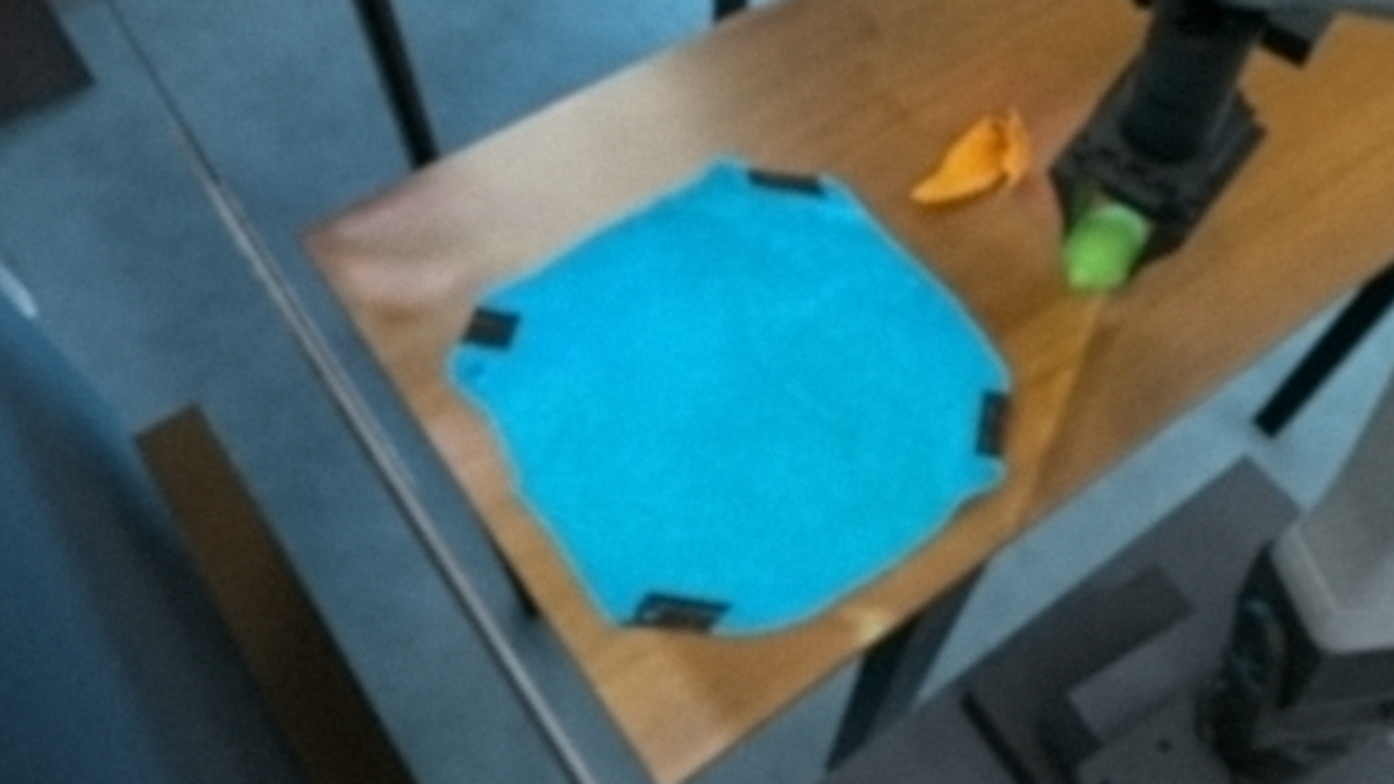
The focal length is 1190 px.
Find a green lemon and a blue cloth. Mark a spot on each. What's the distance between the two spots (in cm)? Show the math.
Green lemon: pixel (1103, 243), depth ≈ 76.0 cm
Blue cloth: pixel (845, 401), depth ≈ 78.8 cm
Gap across the image ≈ 19.1 cm
Depth gap = 78.8 − 76.0 = 2.8 cm
Total distance = √(gap across the image² + depth gap²) = √(19.1² + 2.8²) = 19.3 cm
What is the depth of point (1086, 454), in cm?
77.7
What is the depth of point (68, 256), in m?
1.718
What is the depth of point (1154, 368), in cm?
81.2
